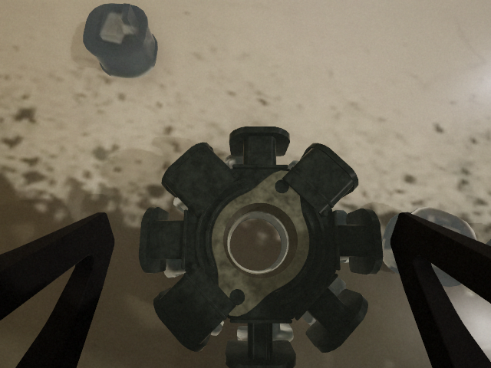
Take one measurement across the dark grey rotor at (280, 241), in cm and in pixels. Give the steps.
Real size ≈ 6.9 cm
Opposite edges: (177, 281), (370, 208)
Size in pixels = √((370 − 177)² + (281 − 208)²) = 206 px
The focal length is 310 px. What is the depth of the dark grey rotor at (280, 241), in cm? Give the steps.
Distance = focal length × real size / size in pixels = 310 × 6.9 / 206 = 10.4 cm
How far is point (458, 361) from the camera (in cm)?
8.1
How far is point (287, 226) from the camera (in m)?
0.12
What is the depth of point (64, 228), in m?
0.09
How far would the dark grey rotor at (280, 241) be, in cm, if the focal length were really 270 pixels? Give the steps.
Distance = focal length × real size / size in pixels = 270 × 6.9 / 206 = 9.0 cm
